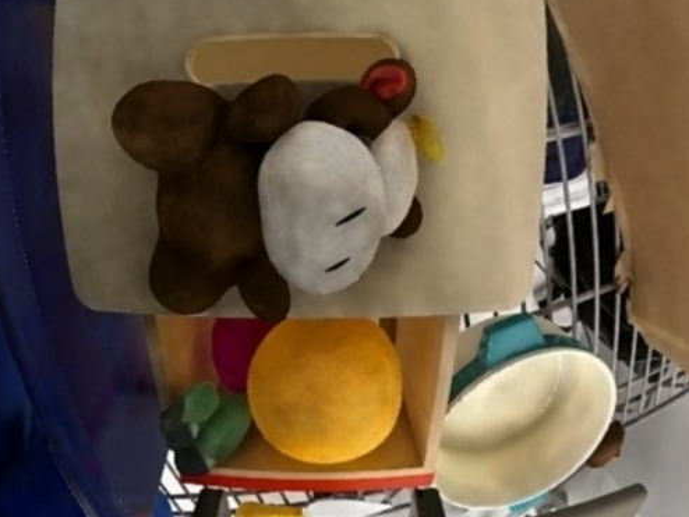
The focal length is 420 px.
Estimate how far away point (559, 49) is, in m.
0.529
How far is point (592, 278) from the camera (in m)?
0.843
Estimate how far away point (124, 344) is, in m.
0.189
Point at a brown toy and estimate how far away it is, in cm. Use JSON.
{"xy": [237, 160], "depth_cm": 8.5}
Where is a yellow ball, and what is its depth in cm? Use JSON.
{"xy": [357, 376], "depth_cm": 13.9}
